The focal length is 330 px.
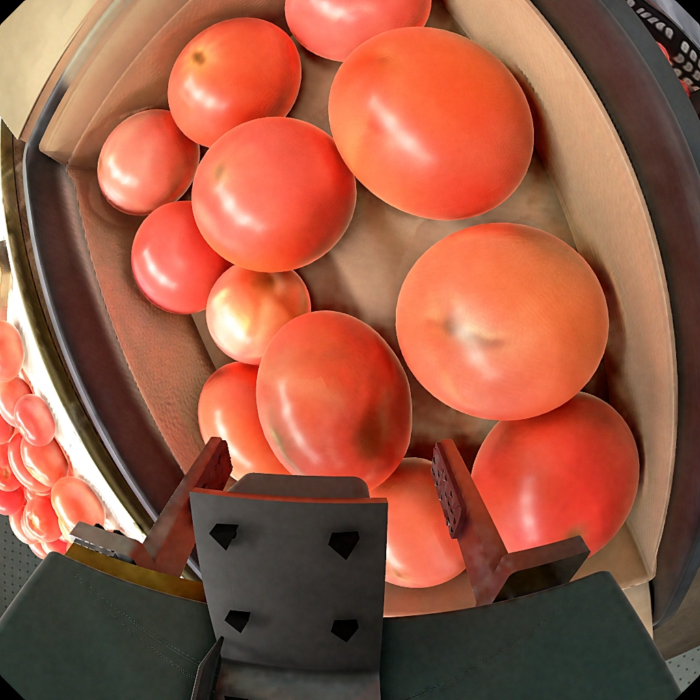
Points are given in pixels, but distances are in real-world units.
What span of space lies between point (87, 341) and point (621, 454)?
31.8cm

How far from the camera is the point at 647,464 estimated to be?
0.117 metres

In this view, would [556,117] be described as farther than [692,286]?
Yes

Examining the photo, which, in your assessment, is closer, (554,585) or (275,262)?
(554,585)

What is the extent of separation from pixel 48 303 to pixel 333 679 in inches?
10.00

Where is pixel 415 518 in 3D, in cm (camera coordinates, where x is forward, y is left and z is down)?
(16.7, -3.7, 9.5)

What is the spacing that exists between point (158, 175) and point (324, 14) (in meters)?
0.146

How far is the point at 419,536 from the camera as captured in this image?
163mm

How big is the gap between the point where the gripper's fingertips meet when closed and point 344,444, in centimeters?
1.0

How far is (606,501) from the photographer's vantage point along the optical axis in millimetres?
107

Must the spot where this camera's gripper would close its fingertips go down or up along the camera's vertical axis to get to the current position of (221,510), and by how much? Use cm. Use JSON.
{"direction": "up", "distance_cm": 2.5}

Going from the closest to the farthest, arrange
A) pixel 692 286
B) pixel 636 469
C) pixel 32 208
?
pixel 692 286
pixel 636 469
pixel 32 208

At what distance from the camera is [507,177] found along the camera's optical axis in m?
0.113

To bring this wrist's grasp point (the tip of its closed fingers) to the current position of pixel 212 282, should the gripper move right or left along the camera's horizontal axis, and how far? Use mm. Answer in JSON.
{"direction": "left", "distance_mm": 80}

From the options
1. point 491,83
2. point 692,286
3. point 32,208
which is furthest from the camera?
point 32,208

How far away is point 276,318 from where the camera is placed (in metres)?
0.181

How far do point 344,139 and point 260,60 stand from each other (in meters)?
0.083

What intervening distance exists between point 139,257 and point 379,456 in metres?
0.189

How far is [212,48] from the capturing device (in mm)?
117

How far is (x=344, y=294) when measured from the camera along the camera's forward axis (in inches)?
8.20

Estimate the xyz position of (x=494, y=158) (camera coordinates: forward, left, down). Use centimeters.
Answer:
(10.4, -5.6, -7.4)

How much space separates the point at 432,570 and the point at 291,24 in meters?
0.333

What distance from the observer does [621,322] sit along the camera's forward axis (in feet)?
0.404

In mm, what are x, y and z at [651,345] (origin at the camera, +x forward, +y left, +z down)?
(98, -127, -2)

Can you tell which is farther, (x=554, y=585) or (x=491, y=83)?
(x=491, y=83)

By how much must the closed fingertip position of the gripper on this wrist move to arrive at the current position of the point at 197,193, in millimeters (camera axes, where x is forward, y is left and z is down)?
(8, 69, -125)

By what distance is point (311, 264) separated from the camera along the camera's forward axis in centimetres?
21.0
